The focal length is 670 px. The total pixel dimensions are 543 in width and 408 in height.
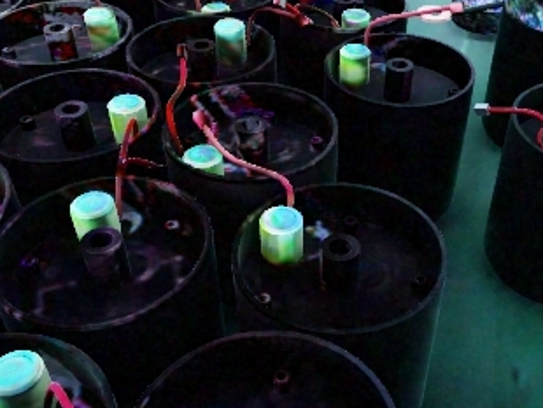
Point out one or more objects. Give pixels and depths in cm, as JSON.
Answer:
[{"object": "black case", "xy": [370, 240], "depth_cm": 25.9}]

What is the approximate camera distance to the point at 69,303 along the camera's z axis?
0.792ft

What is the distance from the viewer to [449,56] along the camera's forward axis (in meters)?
0.346

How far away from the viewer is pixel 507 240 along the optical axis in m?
0.299

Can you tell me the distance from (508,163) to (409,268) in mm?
78

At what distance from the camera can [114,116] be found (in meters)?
0.301

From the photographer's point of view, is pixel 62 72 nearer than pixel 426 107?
No

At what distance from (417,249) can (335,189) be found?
3.9 cm

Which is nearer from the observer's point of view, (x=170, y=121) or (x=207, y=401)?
(x=207, y=401)

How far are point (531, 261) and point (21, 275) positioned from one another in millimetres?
209

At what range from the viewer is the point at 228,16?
14.77 inches

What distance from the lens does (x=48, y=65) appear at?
0.338m

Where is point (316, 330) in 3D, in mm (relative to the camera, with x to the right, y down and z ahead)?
(14, 39, 205)

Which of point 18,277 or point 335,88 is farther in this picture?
point 335,88

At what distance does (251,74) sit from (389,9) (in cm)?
13.1

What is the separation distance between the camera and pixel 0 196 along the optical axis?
0.288m

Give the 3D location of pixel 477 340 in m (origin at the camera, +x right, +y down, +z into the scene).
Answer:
(0.093, 0.062, 0.294)

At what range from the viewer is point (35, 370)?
0.653 feet
